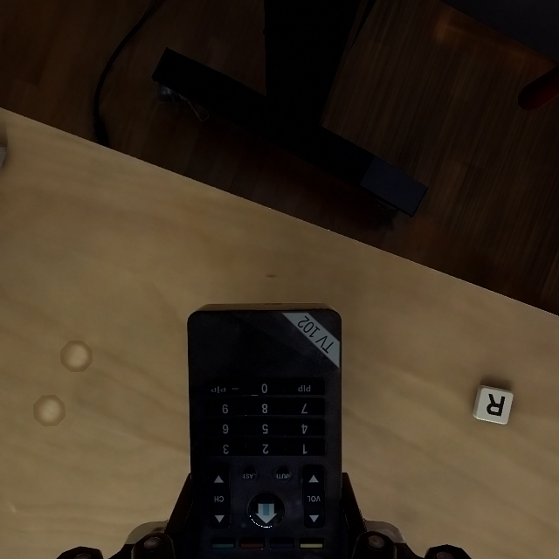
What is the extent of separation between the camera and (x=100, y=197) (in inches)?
8.46

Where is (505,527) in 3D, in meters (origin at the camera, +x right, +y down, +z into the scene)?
(0.130, 0.143, 0.225)

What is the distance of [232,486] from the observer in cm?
13.9

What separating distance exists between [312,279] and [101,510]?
0.579 feet

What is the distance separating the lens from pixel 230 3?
3.088 ft

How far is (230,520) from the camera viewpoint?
0.139 metres

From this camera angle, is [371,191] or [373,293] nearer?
[373,293]

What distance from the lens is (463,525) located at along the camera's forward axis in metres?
0.224

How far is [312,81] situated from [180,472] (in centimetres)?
49.3

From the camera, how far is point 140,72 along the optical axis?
94.1 centimetres

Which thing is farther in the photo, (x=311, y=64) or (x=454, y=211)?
(x=454, y=211)

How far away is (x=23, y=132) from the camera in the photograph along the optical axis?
21.3 cm

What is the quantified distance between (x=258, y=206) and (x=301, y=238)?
3.0 cm

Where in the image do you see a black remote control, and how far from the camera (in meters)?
(260, 450), 0.137 meters

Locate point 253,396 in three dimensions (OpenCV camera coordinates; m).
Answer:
(-0.009, 0.041, 0.137)

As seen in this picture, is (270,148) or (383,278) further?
(270,148)

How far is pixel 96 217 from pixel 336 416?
16.6 cm

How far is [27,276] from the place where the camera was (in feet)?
0.706
